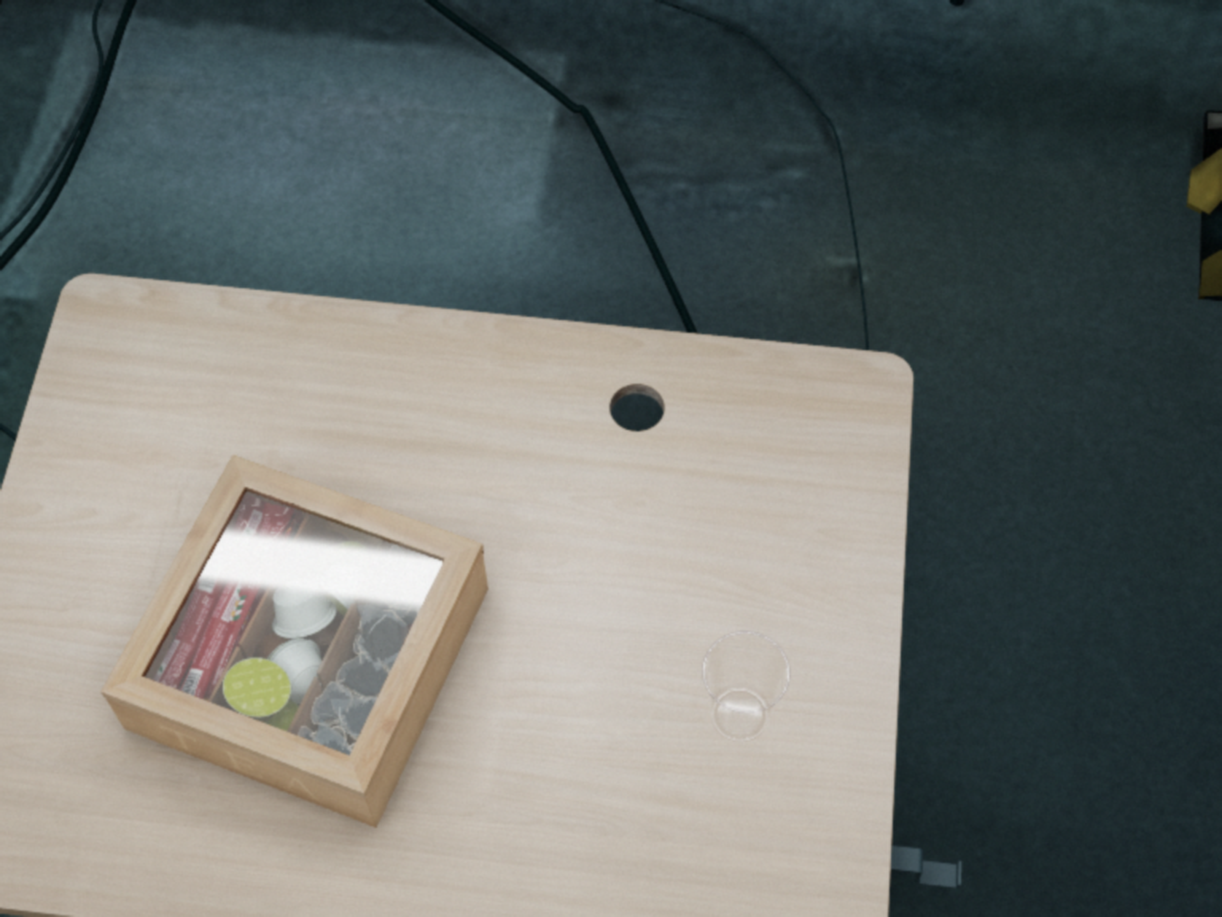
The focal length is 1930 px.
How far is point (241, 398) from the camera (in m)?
1.754
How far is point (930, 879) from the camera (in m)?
1.597
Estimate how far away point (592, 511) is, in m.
1.697
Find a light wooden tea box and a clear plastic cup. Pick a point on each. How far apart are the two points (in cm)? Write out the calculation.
Light wooden tea box: pixel (282, 691), depth ≈ 153.3 cm
Clear plastic cup: pixel (753, 664), depth ≈ 157.8 cm
Offset across the image ≈ 37.7 cm
Depth offset = 157.8 − 153.3 = 4.5 cm
Straight-line distance = √(offset across the image² + depth offset²) = √(37.7² + 4.5²) = 38.0 cm
